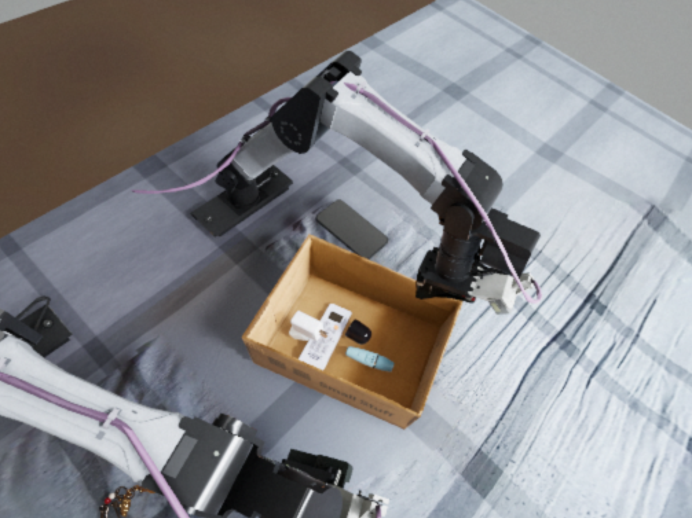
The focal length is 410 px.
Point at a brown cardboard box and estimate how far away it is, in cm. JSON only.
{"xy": [392, 311], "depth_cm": 81.0}
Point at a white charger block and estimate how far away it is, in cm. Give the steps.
Pixel: (300, 324)
Endpoints: (291, 318), (327, 335)
Apparent size = sqrt((327 - 291)**2 + (335 - 318)**2) = 40 px
Physical size ~ 6.7 cm
Depth = focal length * physical size / apparent size = 410 * 6.7 / 40 = 68.7 cm
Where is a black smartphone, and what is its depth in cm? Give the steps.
Pixel: (333, 215)
Endpoints: (326, 208), (378, 251)
Apparent size = sqrt((378 - 326)**2 + (251 - 208)**2) = 67 px
Physical size ~ 15.2 cm
Depth = focal length * physical size / apparent size = 410 * 15.2 / 67 = 93.0 cm
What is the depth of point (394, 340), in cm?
78.1
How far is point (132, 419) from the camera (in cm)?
36.5
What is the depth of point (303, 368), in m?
0.650
